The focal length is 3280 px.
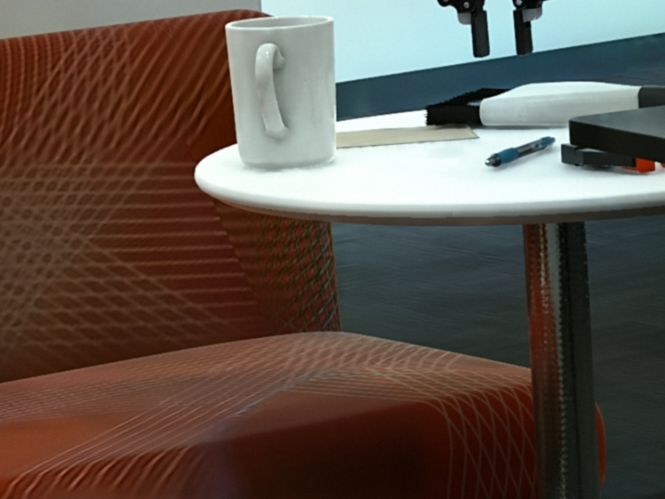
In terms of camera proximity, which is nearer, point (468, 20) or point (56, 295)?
point (468, 20)

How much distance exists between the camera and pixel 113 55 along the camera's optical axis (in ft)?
11.443

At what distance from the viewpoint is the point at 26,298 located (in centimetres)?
344.5

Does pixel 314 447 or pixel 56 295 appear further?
pixel 56 295

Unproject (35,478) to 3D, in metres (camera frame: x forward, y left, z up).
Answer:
(2.911, 0.264, -0.202)

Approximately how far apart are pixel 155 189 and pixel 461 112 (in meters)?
0.649

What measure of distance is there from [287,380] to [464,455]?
0.847 feet

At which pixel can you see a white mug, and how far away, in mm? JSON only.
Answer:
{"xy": [268, 56], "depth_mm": 2711}

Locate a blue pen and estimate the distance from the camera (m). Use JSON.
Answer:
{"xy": [504, 156], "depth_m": 2.701}

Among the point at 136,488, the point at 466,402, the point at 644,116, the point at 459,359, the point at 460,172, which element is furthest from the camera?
the point at 459,359

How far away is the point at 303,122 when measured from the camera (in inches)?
108.65

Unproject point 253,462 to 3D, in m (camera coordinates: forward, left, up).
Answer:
(2.997, 0.072, -0.195)

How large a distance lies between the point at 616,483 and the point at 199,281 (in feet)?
4.119

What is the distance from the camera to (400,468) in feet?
10.058

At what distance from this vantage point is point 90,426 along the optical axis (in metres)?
3.135

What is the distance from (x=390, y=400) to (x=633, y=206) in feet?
2.168

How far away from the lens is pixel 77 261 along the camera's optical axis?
11.393 ft

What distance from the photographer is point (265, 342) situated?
138.59 inches

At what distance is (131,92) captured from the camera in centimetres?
349.0

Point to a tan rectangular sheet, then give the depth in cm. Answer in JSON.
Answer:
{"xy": [377, 135], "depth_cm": 293.2}
